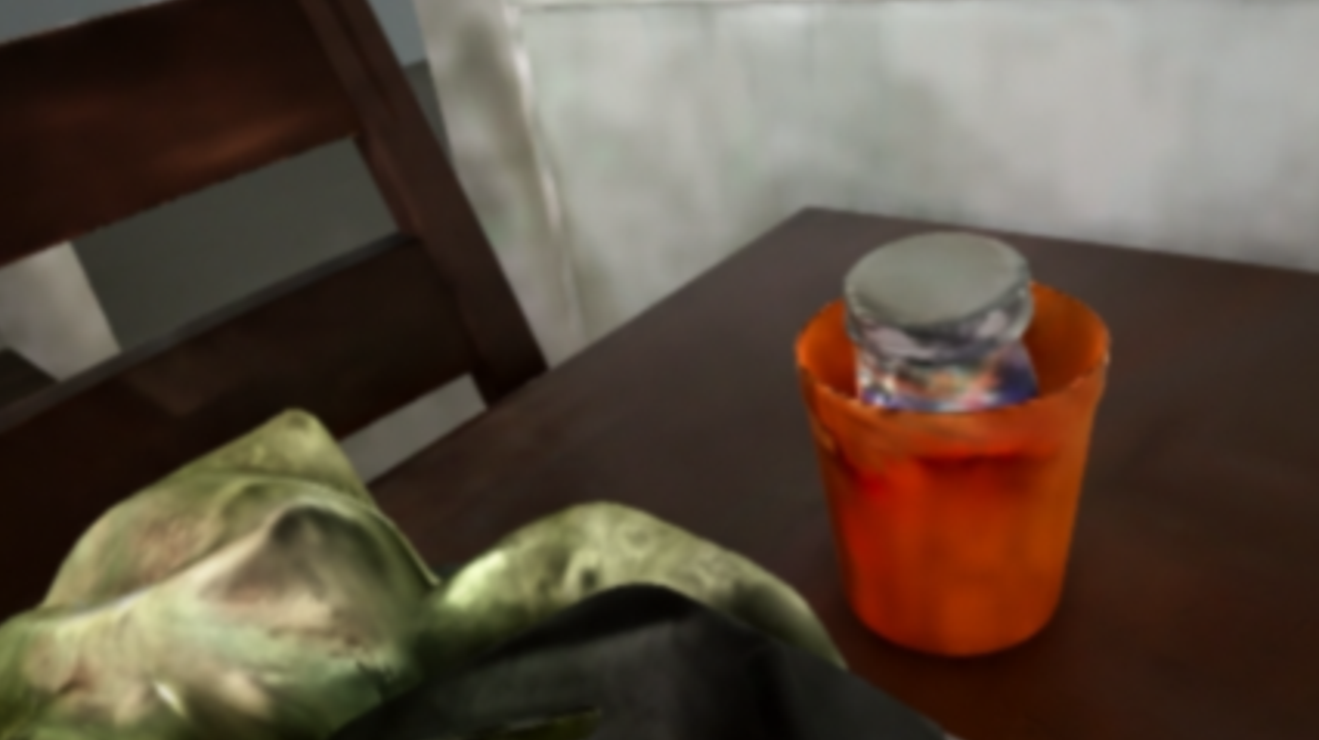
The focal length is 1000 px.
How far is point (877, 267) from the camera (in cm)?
24.5
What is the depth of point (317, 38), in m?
0.44
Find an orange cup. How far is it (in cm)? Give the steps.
Location: (970, 521)
Endpoints: (823, 483), (1082, 462)
Size in pixels = √((1082 - 823)² + (483 - 462)²) = 260 px
Physical size ≈ 6.4 cm
Depth = focal length · physical size / size in pixels = 1000 · 6.4 / 260 = 24.6 cm
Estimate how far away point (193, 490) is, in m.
0.20
